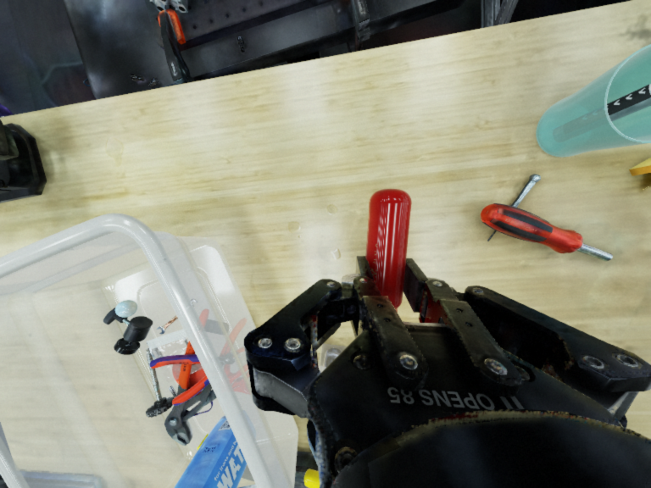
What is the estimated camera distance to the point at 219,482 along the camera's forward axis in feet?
0.866

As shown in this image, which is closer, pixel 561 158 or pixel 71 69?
pixel 561 158

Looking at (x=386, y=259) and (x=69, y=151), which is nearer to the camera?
(x=386, y=259)

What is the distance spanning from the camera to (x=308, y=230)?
303 millimetres

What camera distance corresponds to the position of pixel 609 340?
283 mm

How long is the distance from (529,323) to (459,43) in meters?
0.319

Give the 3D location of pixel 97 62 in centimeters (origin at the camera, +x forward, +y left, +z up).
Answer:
(34.9, 36.1, 28.8)

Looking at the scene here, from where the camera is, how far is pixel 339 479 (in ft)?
0.136

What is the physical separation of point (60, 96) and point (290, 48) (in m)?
1.626

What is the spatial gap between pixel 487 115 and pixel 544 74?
0.070 meters

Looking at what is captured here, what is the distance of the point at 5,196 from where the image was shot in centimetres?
33.6

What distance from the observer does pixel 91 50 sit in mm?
347

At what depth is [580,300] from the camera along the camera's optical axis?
280 millimetres

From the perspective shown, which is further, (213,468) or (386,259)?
(213,468)

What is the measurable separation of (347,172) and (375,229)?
0.542ft

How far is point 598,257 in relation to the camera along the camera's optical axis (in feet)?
0.848

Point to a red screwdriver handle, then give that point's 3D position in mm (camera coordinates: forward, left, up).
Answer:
[542, 229], at (241, -237, 16)

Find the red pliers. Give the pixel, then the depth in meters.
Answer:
(183,359), 0.311 meters

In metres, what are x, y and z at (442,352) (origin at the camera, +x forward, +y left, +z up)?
(0.078, -0.042, -0.038)
